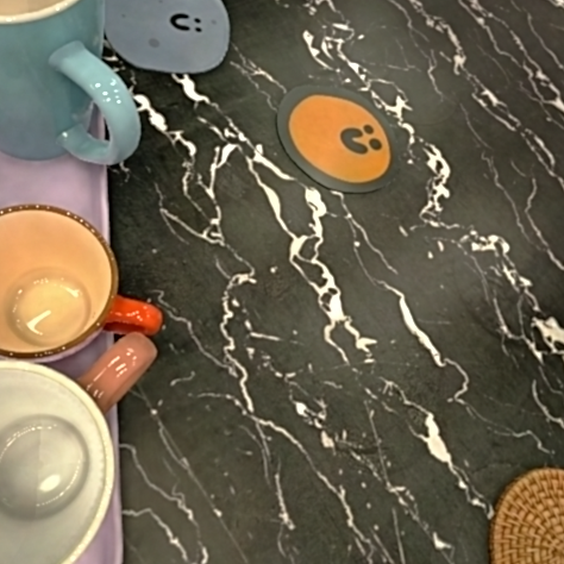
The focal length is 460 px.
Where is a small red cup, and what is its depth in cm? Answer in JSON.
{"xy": [23, 295], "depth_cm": 23.0}
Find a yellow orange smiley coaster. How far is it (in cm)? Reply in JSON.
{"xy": [338, 156], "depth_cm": 31.2}
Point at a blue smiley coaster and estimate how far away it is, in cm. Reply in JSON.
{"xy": [171, 25], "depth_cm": 30.9}
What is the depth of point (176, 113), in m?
0.29
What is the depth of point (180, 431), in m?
0.24
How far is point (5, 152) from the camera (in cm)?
24.9
